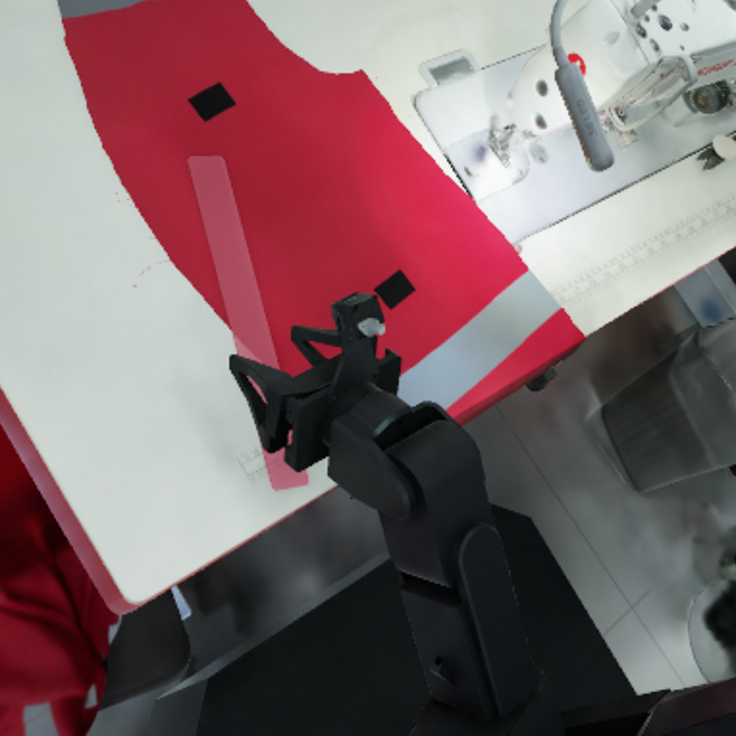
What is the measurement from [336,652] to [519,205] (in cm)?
63.9

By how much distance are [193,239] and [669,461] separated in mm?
1266

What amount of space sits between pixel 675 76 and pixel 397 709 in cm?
86.6

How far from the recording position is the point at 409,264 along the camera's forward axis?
1141 mm

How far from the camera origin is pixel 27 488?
1.273 meters

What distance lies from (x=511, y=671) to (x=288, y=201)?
18.46 inches

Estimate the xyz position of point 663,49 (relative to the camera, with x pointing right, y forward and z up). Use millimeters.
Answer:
(261, 1072, 281)

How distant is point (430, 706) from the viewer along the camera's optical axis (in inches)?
36.26

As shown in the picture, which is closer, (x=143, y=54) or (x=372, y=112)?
(x=143, y=54)

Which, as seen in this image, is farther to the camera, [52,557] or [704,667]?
[704,667]

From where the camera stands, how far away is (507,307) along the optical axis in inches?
46.40

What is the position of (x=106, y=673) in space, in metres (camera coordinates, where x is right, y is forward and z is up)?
(-0.274, 1.272, -0.320)

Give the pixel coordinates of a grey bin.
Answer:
(684,397)

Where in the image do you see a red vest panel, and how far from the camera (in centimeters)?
(426,257), 115.4 centimeters

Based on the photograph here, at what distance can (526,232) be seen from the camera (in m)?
1.224

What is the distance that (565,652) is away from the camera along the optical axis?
169.9 cm

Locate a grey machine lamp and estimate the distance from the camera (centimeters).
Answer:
(592, 133), 95.0 centimeters

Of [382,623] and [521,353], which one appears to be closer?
[521,353]

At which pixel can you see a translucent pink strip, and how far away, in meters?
(228, 234), 1.056 meters

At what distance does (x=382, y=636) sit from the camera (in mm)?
1575

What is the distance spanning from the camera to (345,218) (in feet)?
3.692
